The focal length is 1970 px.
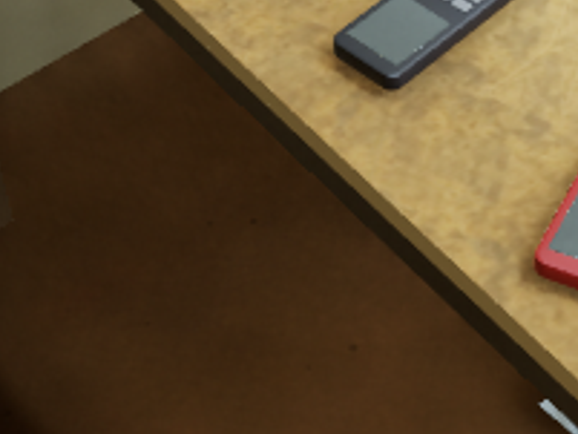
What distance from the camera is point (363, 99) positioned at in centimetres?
108.0

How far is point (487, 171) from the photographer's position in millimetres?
1042

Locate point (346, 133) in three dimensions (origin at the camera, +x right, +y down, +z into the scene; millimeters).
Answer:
(31, -45, 1064)

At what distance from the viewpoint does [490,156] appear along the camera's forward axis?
1.05 metres

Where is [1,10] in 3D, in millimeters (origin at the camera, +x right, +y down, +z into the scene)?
(-289, -208, 1994)

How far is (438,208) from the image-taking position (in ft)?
3.37

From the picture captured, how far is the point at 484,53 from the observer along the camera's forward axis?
1.10 meters

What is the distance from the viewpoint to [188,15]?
1.13 meters

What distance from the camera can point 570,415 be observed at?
105.2cm

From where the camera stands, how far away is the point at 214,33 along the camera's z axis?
1119 millimetres

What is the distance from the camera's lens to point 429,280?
3.661 ft
